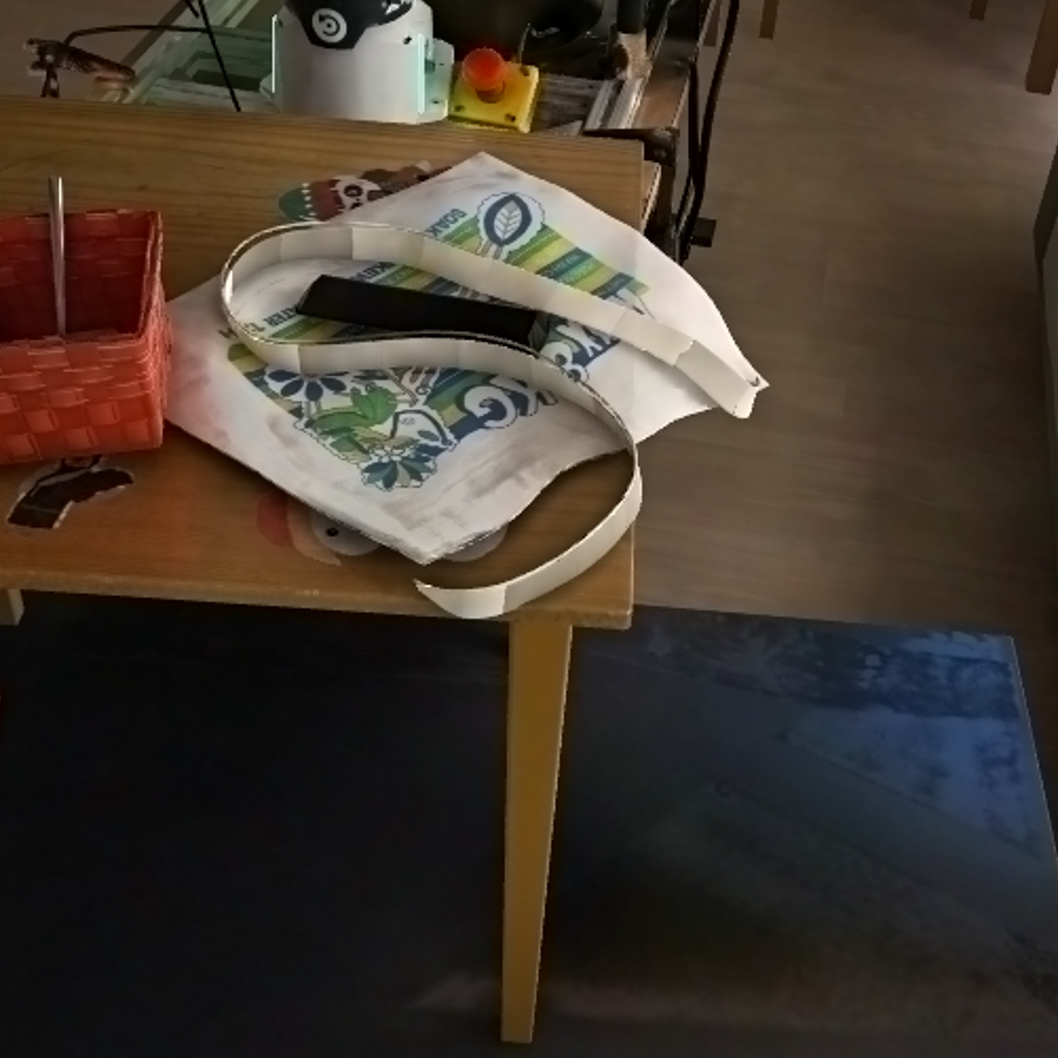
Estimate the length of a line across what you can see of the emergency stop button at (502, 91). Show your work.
Actual size ≈ 8.4 cm
Opposite edges: (456, 82), (538, 98)
Size in pixels = √((538 - 456)² + (98 - 82)²) = 84 px
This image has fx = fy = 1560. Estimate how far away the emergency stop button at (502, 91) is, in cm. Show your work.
Depth = focal length · actual size / size in pixels = 1560 · 8.4 / 84 = 156.0 cm
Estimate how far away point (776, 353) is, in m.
2.621
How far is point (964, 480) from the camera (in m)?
2.397
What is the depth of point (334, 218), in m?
1.057
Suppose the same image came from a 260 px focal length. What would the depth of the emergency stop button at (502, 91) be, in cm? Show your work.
Depth = focal length · actual size / size in pixels = 260 · 8.4 / 84 = 26.0 cm
